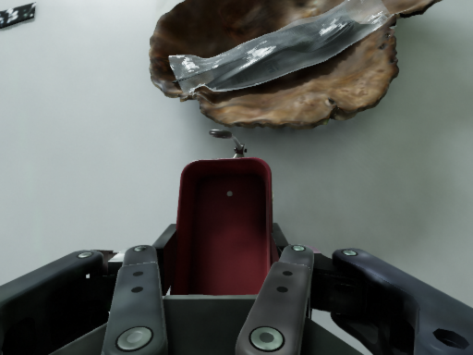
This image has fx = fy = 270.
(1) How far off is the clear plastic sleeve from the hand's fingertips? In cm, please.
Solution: 19.3 cm
